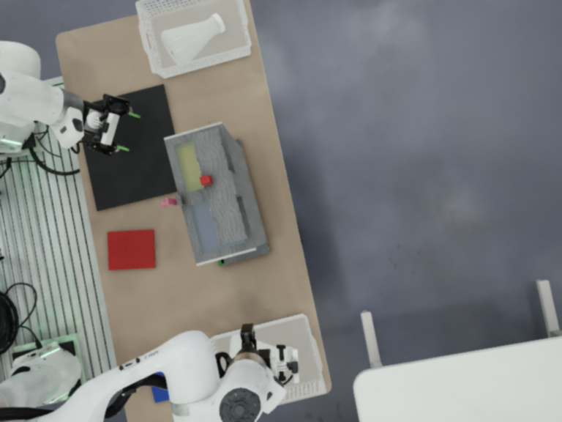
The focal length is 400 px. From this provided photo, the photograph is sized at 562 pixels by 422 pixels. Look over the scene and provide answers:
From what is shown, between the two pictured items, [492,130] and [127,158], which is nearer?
[127,158]

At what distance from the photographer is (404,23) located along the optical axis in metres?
2.063

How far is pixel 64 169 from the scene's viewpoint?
4.430ft

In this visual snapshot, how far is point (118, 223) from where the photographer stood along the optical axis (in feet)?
3.882

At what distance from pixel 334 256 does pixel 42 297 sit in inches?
50.28

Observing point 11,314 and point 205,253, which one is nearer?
point 205,253

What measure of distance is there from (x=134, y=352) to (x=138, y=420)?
7.71 inches

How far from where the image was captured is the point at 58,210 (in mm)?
1346

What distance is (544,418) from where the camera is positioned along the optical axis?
3.583 ft

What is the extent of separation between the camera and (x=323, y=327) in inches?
79.79

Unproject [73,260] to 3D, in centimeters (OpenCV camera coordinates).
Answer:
(-68.8, 16.4, 133.5)

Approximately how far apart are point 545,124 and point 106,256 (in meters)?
2.085

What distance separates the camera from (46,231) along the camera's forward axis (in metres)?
1.345

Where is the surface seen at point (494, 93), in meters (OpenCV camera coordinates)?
(1.074, -0.591, 2.025)

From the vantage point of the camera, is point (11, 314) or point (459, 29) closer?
point (11, 314)

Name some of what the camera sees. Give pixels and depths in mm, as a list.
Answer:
- red square panel [142,247]: 1172 mm
- grey box [210,178]: 788 mm
- white conical flask [183,51]: 1101 mm

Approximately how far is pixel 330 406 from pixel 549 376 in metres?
1.160

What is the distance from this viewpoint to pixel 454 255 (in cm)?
200.5
